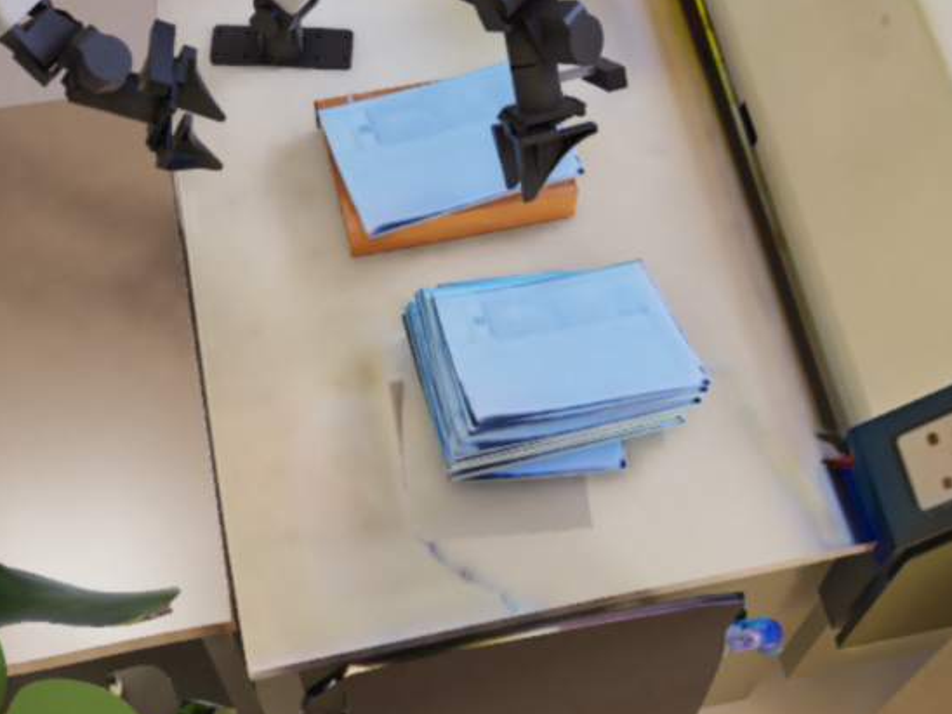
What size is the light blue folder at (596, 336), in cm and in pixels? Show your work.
True size ≈ 29.2 cm
Opposite edges: (451, 365), (677, 321)
Apparent size = √((677 - 451)² + (365 - 321)²) = 230 px
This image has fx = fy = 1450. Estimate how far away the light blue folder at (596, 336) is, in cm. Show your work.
Depth = focal length × true size / apparent size = 1450 × 29.2 / 230 = 184.1 cm
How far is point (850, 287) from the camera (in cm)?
186.3
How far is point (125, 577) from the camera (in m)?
1.723
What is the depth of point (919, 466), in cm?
174.2
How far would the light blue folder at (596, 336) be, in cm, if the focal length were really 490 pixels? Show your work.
Depth = focal length × true size / apparent size = 490 × 29.2 / 230 = 62.2 cm
